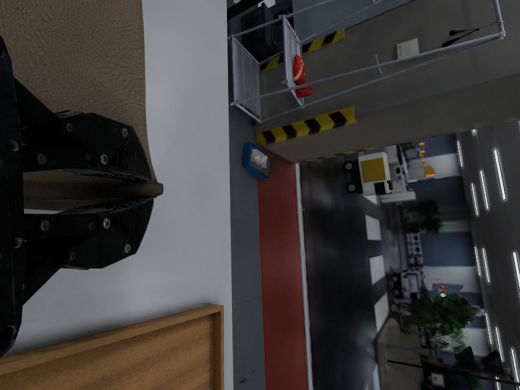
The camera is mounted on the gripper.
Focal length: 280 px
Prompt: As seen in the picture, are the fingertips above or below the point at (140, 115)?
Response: In the picture, the fingertips are below the point at (140, 115).

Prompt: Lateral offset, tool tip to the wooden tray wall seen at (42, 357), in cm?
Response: Probably 12.5cm left.

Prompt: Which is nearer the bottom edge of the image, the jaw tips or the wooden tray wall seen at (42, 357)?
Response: The wooden tray wall seen at (42, 357) is closer to the bottom edge than the jaw tips.

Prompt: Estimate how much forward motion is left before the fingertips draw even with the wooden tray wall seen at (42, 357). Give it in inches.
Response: 1.9in ahead.

